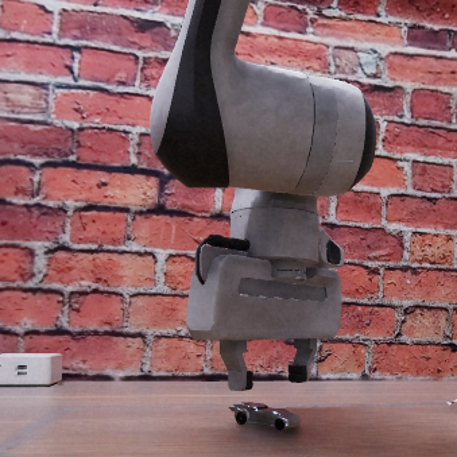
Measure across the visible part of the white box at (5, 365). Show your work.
Actual size ~ 4.9 cm
Edges: (5, 353), (5, 386)
Size in pixels = 386 - 353 = 33 px
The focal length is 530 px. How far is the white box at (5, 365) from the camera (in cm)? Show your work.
Distance from the camera = focal length * actual size / size in pixels = 530 * 4.9 / 33 = 78.7 cm
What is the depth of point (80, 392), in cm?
74.0
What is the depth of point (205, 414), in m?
0.588
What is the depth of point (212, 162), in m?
0.391
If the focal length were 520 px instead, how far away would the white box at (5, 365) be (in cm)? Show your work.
Distance from the camera = focal length * actual size / size in pixels = 520 * 4.9 / 33 = 77.2 cm
